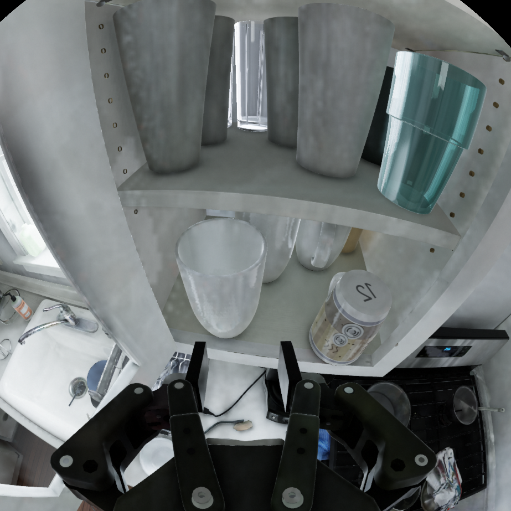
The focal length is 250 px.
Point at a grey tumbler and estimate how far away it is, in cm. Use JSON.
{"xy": [171, 52], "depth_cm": 12.3}
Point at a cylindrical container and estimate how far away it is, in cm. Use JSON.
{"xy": [366, 295], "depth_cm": 25.0}
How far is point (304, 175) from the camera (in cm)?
21.5
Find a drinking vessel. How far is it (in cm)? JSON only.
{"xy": [228, 284], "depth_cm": 22.7}
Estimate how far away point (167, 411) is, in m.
0.095
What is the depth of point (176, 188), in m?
0.196
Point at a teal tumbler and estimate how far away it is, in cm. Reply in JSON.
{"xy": [428, 99], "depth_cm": 10.6}
